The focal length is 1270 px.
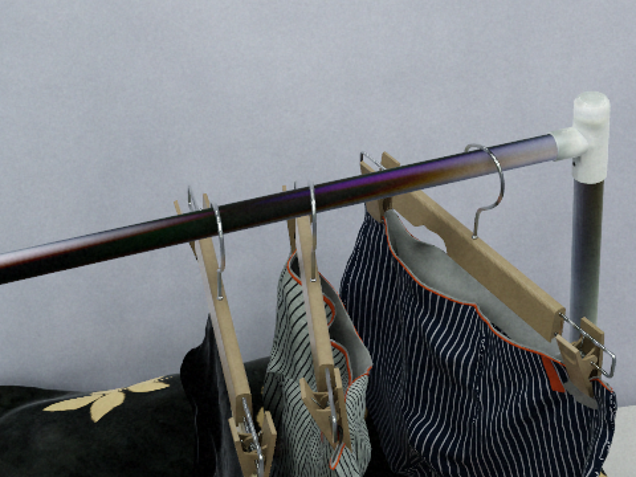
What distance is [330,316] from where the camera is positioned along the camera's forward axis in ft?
3.205

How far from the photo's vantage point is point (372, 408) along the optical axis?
1147 mm

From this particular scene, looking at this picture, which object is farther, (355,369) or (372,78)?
(372,78)

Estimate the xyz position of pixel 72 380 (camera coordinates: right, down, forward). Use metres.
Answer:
(-0.251, 0.145, 1.304)

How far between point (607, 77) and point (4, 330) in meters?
0.637

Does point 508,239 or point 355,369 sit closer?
point 355,369

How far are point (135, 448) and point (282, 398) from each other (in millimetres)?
190

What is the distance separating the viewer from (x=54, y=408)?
1209 millimetres

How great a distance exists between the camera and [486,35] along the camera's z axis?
1.162 meters

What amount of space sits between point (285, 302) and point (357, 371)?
95 millimetres

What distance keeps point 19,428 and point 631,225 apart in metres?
0.648

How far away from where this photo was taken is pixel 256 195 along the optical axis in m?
1.216

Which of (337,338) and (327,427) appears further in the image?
(337,338)

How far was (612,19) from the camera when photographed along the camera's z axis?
1176 millimetres

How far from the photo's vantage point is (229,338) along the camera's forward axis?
0.828 metres

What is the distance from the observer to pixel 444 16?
1143 millimetres

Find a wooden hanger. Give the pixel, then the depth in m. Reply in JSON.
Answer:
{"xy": [325, 408], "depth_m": 0.787}

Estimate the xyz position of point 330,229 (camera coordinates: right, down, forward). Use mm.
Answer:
(13, -9, 1255)
